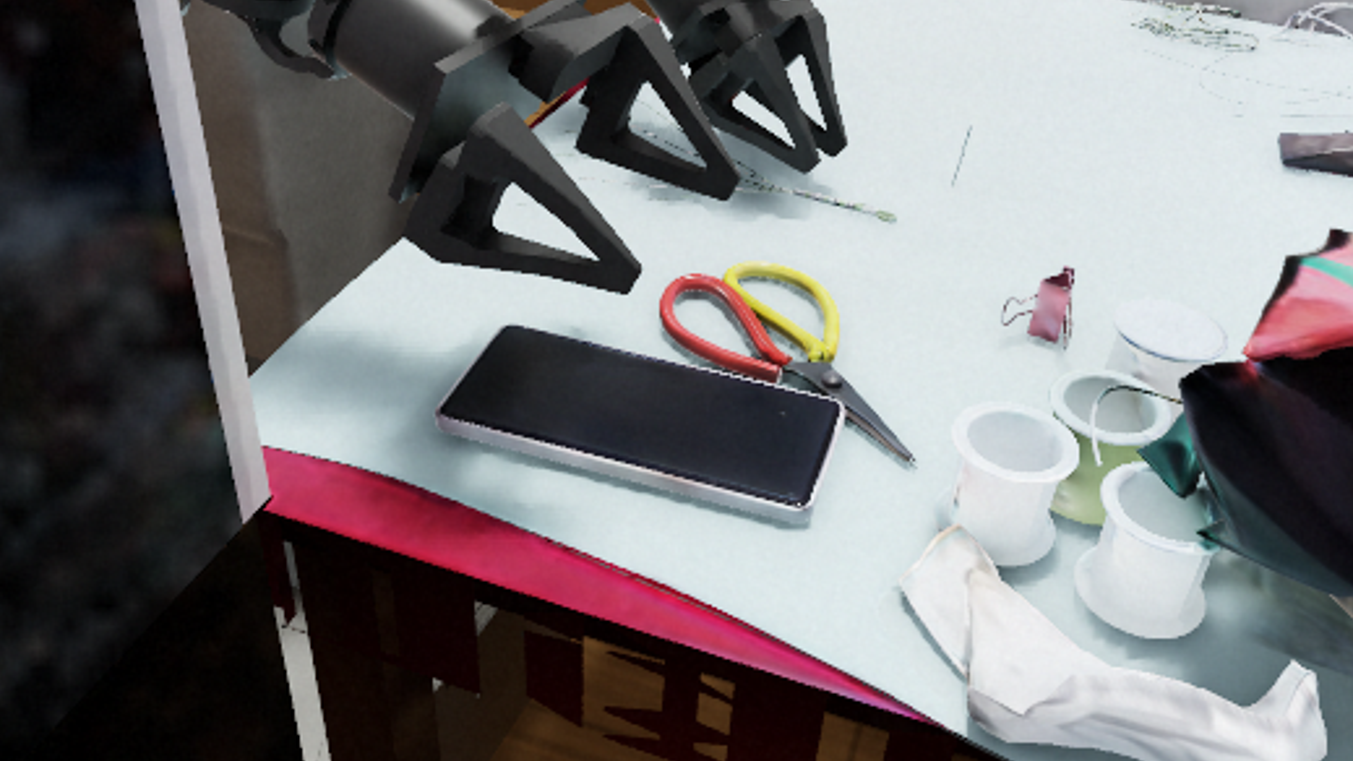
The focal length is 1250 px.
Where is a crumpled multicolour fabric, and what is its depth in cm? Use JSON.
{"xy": [1346, 454], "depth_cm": 39.3}
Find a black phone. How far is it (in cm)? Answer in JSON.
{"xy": [791, 431], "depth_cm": 53.5}
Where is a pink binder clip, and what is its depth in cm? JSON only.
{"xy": [1049, 314], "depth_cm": 61.3}
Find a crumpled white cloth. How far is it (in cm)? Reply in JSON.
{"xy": [981, 621], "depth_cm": 45.0}
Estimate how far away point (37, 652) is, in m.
0.392
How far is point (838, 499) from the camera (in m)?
0.518
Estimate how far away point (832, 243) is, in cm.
68.8
